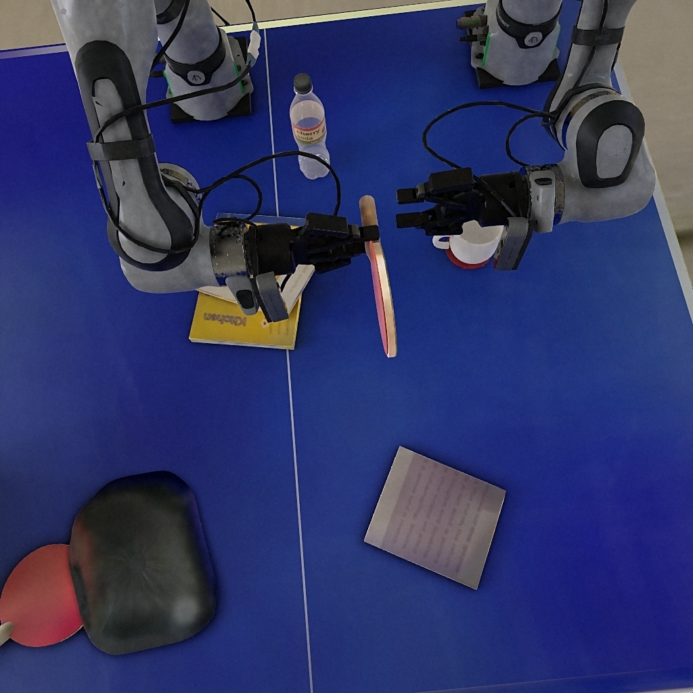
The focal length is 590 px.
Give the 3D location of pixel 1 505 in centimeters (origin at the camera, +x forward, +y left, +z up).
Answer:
(102.7, 59.6, -27.4)

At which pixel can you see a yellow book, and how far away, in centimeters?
(225, 317), 110.1 centimeters

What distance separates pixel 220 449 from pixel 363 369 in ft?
0.946

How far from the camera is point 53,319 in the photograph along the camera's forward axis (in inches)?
44.79

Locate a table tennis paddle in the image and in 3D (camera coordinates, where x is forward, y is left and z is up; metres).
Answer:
(375, 256), at (0.757, -0.037, 0.115)

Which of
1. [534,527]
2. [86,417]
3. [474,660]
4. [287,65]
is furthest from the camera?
[287,65]

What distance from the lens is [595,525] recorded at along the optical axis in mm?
971

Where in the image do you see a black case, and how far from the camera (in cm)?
[156, 584], 95.0 cm

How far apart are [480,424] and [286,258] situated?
45.8cm

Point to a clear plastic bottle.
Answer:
(307, 108)

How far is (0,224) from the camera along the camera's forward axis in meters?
1.213

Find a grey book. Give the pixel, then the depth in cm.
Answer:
(432, 503), 98.0 cm

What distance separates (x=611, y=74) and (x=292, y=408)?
0.977 meters

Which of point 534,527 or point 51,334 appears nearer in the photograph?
point 534,527

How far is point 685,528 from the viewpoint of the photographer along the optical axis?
0.963 m

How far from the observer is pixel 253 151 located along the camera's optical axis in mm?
1242

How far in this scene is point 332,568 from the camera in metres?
0.968

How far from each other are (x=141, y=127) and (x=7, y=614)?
0.799 meters

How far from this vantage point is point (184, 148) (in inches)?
49.32

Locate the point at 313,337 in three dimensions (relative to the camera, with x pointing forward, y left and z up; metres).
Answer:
(1.101, 0.062, 0.017)

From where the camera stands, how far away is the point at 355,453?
102.7cm

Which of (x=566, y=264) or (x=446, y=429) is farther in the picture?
(x=566, y=264)
